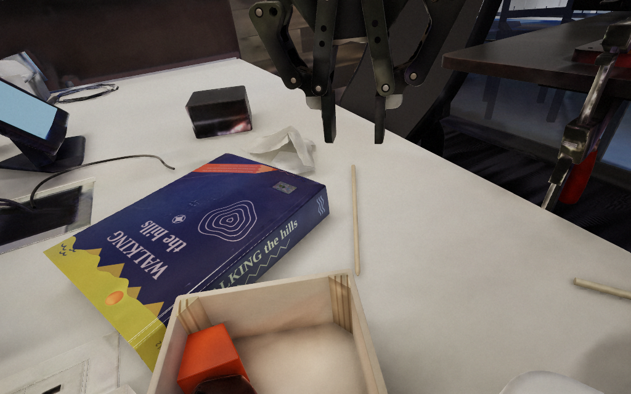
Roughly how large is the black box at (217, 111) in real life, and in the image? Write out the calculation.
Physical size ~ 12.5 cm
Edge pixels: (188, 116), (250, 106)
Size in pixels = sqrt((250 - 188)**2 + (116 - 106)**2) = 63 px
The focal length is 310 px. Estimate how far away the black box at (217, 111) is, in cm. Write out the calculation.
Depth = focal length * physical size / size in pixels = 310 * 12.5 / 63 = 61.5 cm
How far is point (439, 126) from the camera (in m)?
0.85
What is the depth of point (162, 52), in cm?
126.3
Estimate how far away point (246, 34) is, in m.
1.65
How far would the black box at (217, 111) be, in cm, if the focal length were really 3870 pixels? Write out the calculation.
Depth = focal length * physical size / size in pixels = 3870 * 12.5 / 63 = 767.9 cm
